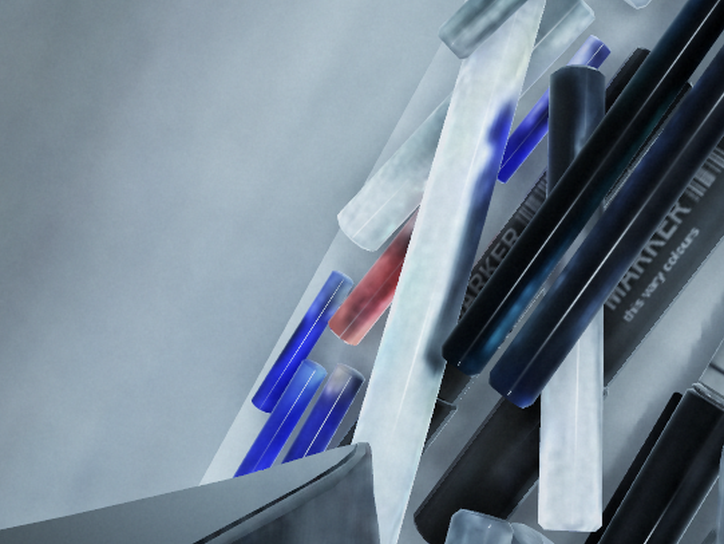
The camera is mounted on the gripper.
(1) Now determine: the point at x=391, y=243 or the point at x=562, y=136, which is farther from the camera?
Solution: the point at x=391, y=243
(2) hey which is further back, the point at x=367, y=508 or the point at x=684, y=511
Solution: the point at x=684, y=511
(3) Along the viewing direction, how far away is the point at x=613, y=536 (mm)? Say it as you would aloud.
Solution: one hundred ninety-one millimetres
